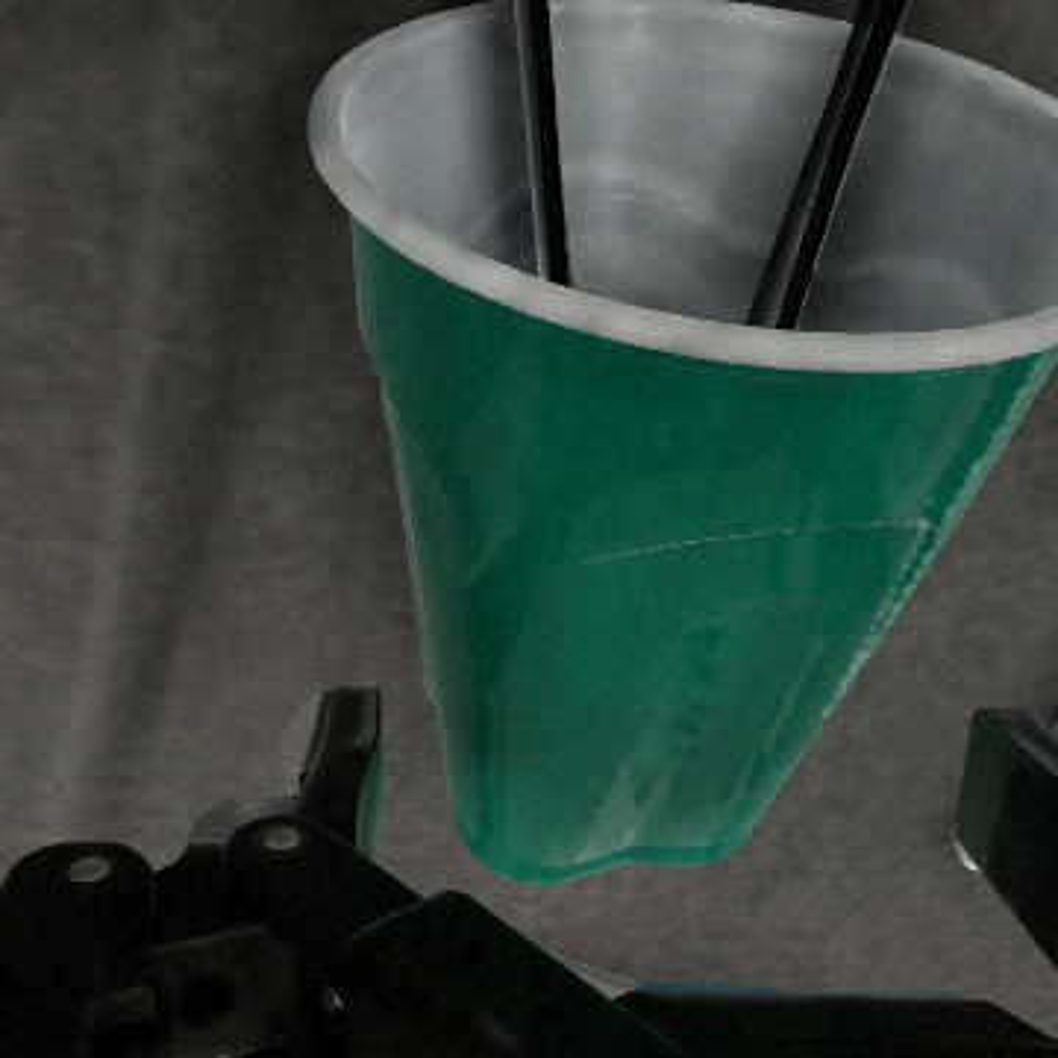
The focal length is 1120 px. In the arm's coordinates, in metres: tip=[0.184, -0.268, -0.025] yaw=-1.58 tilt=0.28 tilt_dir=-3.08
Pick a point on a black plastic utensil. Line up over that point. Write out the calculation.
Black plastic utensil: pixel (774, 310)
Where the gripper would land: (615, 536)
Error right in the image ≈ 0.018 m
Error up in the image ≈ 0.053 m
Image right, in the arm's axes = (cos(yaw), sin(yaw)) = (cos(-1.58), sin(-1.58)) = (-0.009, -1.000)
Image up, in the arm's axes = (-sin(yaw), cos(yaw)) = (1.000, -0.009)
Move = error right * image right + error up * image up = 0.018 * (-0.009, -1.000) + 0.053 * (1.000, -0.009) = (0.053, -0.018) m
New position = tip + move = (0.184, -0.268) + (0.053, -0.018) = (0.237, -0.286) m
Distance to move = sqrt(0.053^2 + (-0.018)^2) = 0.056 m
Lined up to begin with (within 0.02 m)? 0.056 >= 0.02, so no
